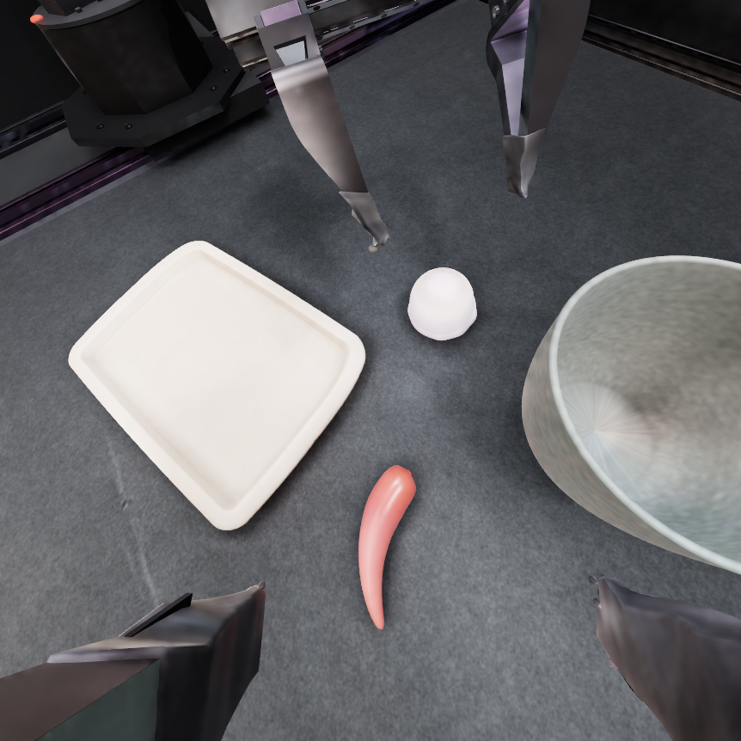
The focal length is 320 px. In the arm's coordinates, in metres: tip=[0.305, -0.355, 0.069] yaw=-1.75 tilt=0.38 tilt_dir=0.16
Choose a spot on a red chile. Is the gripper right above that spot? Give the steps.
Red chile: pixel (384, 498)
Going straight down, the gripper lands at: (425, 522)
Offset right in the image: about -0.021 m
Offset up in the image: about 0.014 m
Image right, in the arm's axes = (cos(yaw), sin(yaw)) = (cos(-1.75), sin(-1.75)) = (-0.178, -0.984)
Image up, in the arm's axes = (-sin(yaw), cos(yaw)) = (0.984, -0.178)
Move = offset right * image right + offset up * image up = -0.021 * (-0.178, -0.984) + 0.014 * (0.984, -0.178) = (0.018, 0.018) m
Goal = tip + move = (0.305, -0.355) + (0.018, 0.018) = (0.323, -0.337) m
Distance to move = sqrt(0.018^2 + 0.018^2) = 0.025 m
Lined up (within 0.02 m)? 0.025 >= 0.02, so no
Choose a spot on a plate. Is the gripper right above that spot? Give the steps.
Plate: pixel (226, 435)
Going straight down, the gripper lands at: (425, 522)
Offset right in the image: about -0.129 m
Offset up in the image: about 0.050 m
Image right, in the arm's axes = (cos(yaw), sin(yaw)) = (cos(-1.75), sin(-1.75)) = (-0.178, -0.984)
Image up, in the arm's axes = (-sin(yaw), cos(yaw)) = (0.984, -0.178)
Move = offset right * image right + offset up * image up = -0.129 * (-0.178, -0.984) + 0.050 * (0.984, -0.178) = (0.072, 0.118) m
Goal = tip + move = (0.305, -0.355) + (0.072, 0.118) = (0.377, -0.237) m
Distance to move = sqrt(0.072^2 + 0.118^2) = 0.138 m
Lined up (within 0.02 m)? 0.138 >= 0.02, so no
